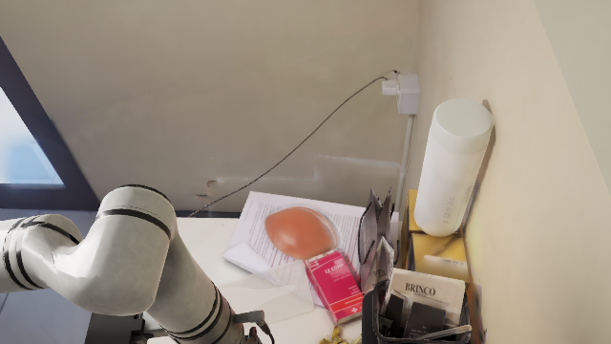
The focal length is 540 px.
1. Check the photo: how much farther is the dark grey gift bag near <380, 218> than pixel <184, 298>?
[a] 0.503 m [b] 0.851 m [c] 0.176 m [d] 0.298 m
[a]
2. From the white bottle near <434, 210>, how far is the dark grey gift bag near <380, 218>?
[a] 0.332 m [b] 1.162 m [c] 0.621 m [d] 0.178 m
[d]
3. How much farther off is pixel <288, 215> than pixel <156, 191>?
[a] 0.379 m [b] 0.564 m [c] 0.255 m [d] 0.171 m
[b]
4. In this picture, how far from the camera is the pink medicine box near <335, 271>?
[a] 0.914 m [b] 4.163 m [c] 1.950 m
[a]
5. Estimate the distance between the camera and pixel <419, 329>.
[a] 0.357 m [b] 3.179 m [c] 0.741 m [d] 1.534 m
[c]
